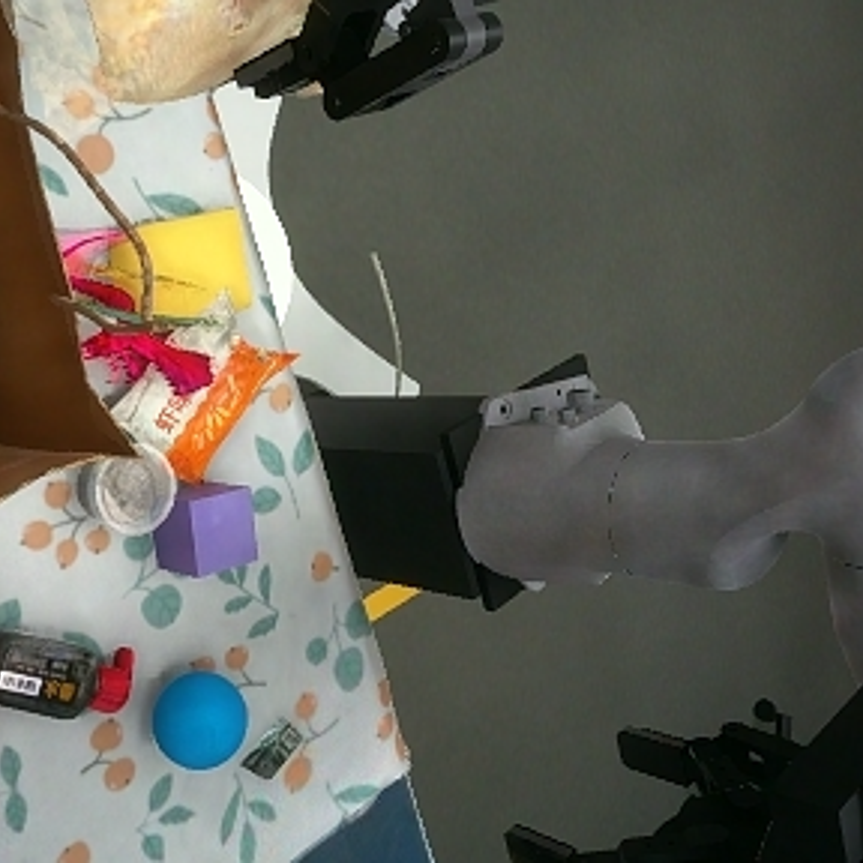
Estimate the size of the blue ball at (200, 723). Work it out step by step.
Physical size ≈ 6.3 cm
Edge pixels: (200, 671), (200, 770)
Apparent size = 770 - 671 = 99 px
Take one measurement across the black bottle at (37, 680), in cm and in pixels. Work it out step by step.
Physical size ≈ 4.5 cm
Edge pixels: (31, 713), (47, 638)
Apparent size = √((47 - 31)² + (713 - 638)²) = 77 px
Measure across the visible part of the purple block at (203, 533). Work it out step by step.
Physical size ≈ 6.1 cm
Edge pixels: (198, 485), (208, 575)
Apparent size = √((208 - 198)² + (575 - 485)²) = 91 px
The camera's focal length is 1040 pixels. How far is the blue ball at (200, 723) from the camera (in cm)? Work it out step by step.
Depth = focal length · physical size / apparent size = 1040 · 6.3 / 99 = 66.2 cm
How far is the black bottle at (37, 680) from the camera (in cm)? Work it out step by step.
Depth = focal length · physical size / apparent size = 1040 · 4.5 / 77 = 60.8 cm
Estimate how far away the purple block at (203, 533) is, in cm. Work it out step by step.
Depth = focal length · physical size / apparent size = 1040 · 6.1 / 91 = 69.7 cm
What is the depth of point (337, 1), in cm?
32.1
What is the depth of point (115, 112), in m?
0.684
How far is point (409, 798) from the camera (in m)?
0.871
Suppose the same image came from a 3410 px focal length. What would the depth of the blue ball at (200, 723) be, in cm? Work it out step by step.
Depth = focal length · physical size / apparent size = 3410 · 6.3 / 99 = 217.0 cm
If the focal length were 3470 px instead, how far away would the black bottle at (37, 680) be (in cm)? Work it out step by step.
Depth = focal length · physical size / apparent size = 3470 · 4.5 / 77 = 202.8 cm
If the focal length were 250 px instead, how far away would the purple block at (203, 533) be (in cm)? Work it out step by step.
Depth = focal length · physical size / apparent size = 250 · 6.1 / 91 = 16.8 cm
